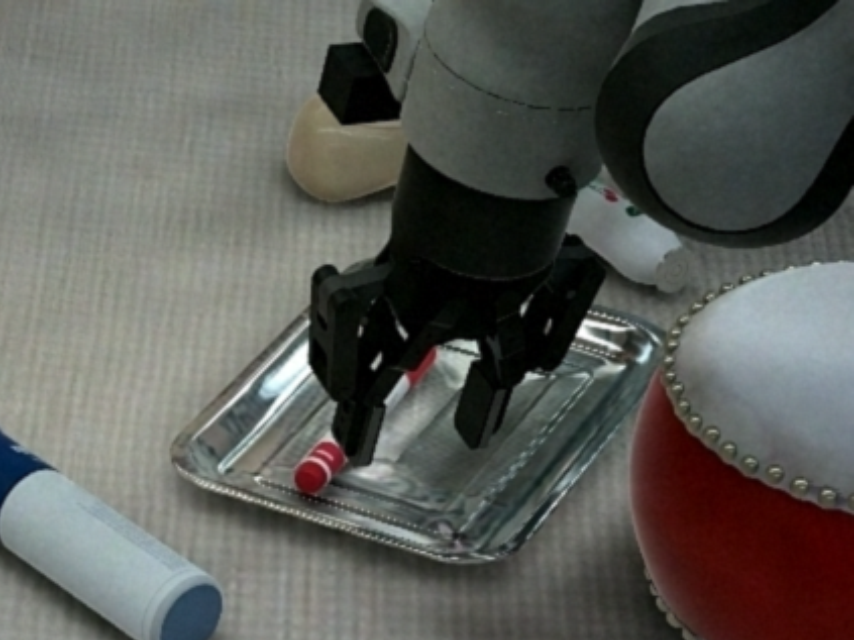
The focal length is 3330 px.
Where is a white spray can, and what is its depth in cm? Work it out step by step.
Pixel: (69, 554)
Edge pixels: (83, 603), (137, 525)
Apparent size = sqrt((137 - 83)^2 + (603 - 525)^2) = 95 px
True size: about 4.4 cm
Distance from the camera = focal length * true size / apparent size = 3330 * 4.4 / 95 = 154.2 cm
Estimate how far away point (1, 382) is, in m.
1.72
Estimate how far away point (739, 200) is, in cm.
124.1
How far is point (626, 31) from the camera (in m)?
1.33
